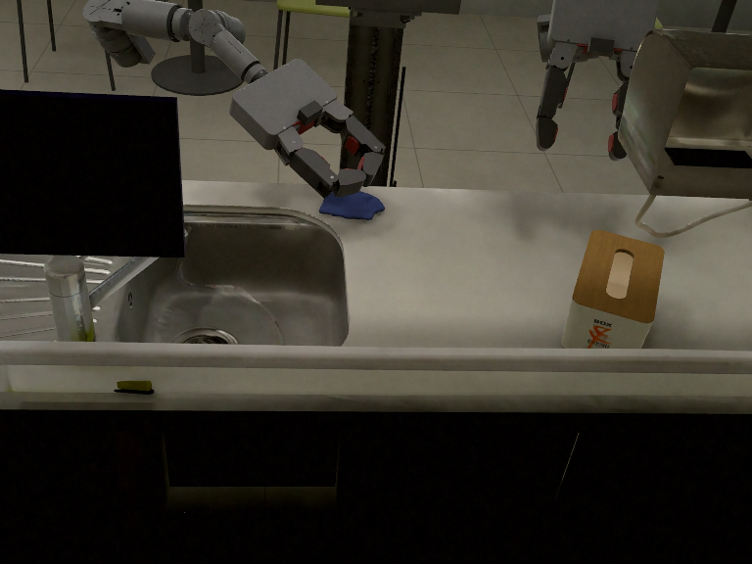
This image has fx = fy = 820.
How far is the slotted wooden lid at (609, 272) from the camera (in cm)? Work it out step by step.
Real span: about 12.3 cm
Endpoints: (581, 264), (658, 286)
Apparent span = sqrt((658 - 581)^2 + (286 - 264)^2) = 80 px
Distance = focal length * real span / apparent span = 820 * 12.3 / 80 = 126.1 cm
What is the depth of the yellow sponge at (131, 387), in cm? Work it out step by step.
Real span: about 4.6 cm
Endpoints: (118, 387), (151, 387)
Apparent span = 151 - 118 = 33 px
Distance = focal length * real span / apparent span = 820 * 4.6 / 33 = 114.3 cm
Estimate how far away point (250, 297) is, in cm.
159.1
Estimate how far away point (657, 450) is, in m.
1.272
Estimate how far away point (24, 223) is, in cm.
92.8
